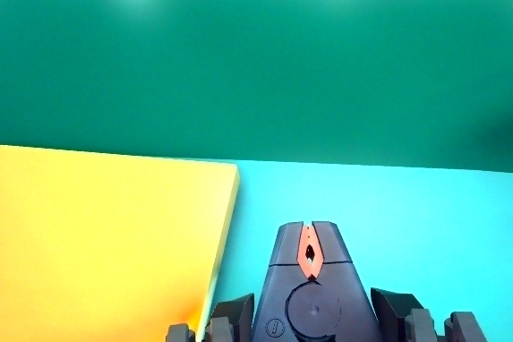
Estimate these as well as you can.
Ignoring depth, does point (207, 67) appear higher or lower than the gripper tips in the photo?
Point (207, 67) is higher in the photo.
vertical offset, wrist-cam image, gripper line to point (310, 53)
17.2 cm up in the wrist view.
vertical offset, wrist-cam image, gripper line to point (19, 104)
11.7 cm up in the wrist view.
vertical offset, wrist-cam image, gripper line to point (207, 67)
15.6 cm up in the wrist view.
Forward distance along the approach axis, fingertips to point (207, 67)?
About 23.8 cm, forward only.
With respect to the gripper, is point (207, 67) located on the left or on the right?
Confirmed: left.
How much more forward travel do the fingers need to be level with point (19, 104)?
21.7 cm.
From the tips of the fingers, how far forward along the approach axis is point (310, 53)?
About 24.6 cm, forward only.
